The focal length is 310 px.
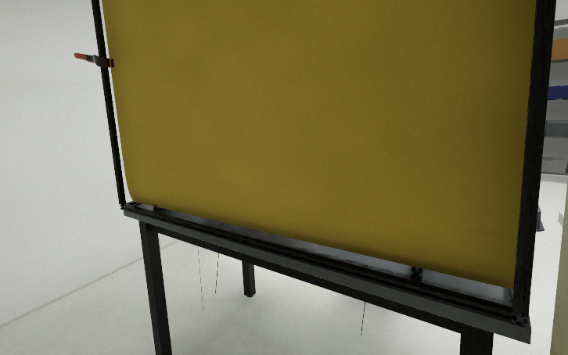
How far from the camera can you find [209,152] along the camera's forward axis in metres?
0.91

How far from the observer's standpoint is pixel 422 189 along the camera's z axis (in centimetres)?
62.7

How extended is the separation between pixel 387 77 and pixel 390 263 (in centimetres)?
42.3

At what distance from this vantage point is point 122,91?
3.523ft

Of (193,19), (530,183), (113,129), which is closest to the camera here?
(530,183)

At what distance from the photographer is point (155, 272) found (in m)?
1.26

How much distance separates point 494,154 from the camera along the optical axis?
554 mm

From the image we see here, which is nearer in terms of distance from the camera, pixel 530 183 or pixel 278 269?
pixel 530 183

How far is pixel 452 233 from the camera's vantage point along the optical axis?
24.52 inches

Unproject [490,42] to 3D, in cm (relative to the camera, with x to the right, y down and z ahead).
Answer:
(32.5, -21.6, 51.7)

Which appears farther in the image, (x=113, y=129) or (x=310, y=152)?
(x=113, y=129)

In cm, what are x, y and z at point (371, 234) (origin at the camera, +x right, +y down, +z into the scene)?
(18.4, 12.0, 71.2)

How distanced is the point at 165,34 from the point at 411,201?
2.665ft

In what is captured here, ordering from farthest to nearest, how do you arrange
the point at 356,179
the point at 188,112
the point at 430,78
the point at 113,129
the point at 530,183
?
the point at 113,129
the point at 188,112
the point at 356,179
the point at 430,78
the point at 530,183

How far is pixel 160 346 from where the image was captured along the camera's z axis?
4.377 feet

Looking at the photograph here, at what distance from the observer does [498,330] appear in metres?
0.60

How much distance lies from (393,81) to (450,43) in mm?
105

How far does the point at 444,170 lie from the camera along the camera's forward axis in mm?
598

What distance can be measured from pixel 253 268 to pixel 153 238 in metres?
0.75

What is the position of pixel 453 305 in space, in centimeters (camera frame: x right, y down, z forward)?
(30.3, 22.9, 62.4)

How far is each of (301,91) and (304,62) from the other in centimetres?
6.2

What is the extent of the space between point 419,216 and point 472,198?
97 mm

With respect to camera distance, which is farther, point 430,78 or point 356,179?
point 356,179
